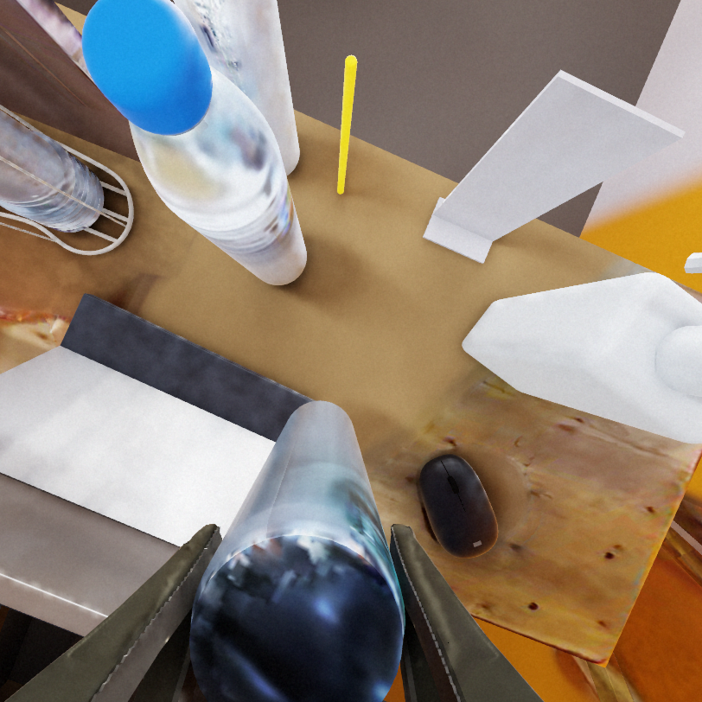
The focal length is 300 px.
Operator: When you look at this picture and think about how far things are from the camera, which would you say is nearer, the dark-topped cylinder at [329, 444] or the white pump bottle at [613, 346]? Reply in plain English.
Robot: Going with the dark-topped cylinder.
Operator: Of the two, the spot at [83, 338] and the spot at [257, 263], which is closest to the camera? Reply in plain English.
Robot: The spot at [257, 263], I think.
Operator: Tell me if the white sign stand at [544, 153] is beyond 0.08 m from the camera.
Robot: yes
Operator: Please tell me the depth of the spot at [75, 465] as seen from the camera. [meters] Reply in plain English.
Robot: Looks like 0.196 m.
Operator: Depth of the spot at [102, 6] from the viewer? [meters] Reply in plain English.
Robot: 0.068 m.
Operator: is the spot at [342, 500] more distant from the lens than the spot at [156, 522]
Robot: no
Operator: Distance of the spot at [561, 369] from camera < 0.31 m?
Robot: yes
